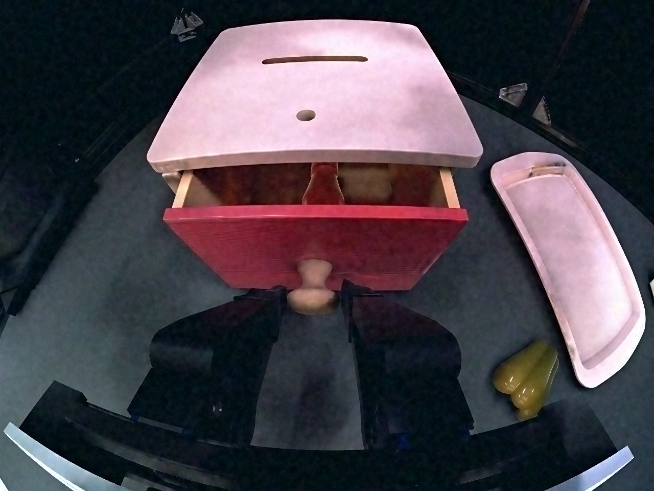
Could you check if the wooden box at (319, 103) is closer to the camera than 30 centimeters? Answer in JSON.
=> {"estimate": true}
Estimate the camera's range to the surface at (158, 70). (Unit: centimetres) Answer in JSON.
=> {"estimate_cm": 34.8}
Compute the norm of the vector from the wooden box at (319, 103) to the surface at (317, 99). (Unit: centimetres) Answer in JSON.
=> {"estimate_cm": 0.3}
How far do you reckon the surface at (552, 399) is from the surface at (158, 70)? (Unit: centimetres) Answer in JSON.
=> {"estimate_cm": 64.2}
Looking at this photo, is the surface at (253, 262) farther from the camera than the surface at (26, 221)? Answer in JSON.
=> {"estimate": false}
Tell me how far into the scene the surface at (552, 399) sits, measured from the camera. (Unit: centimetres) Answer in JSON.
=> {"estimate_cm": 14.7}
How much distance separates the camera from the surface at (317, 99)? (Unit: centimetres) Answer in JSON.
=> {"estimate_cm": 11.6}
